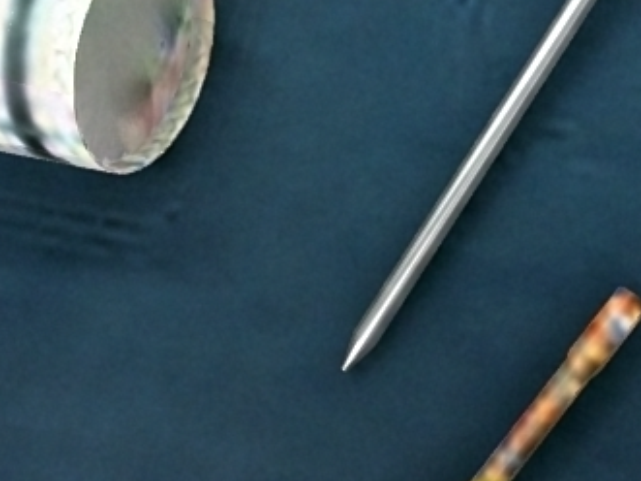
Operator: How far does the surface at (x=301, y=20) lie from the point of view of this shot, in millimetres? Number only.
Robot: 198
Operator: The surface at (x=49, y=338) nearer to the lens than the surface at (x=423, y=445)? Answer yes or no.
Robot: no
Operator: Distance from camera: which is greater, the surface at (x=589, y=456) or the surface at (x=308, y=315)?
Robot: surface at (x=308, y=315)
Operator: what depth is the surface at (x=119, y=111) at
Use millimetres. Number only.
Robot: 183
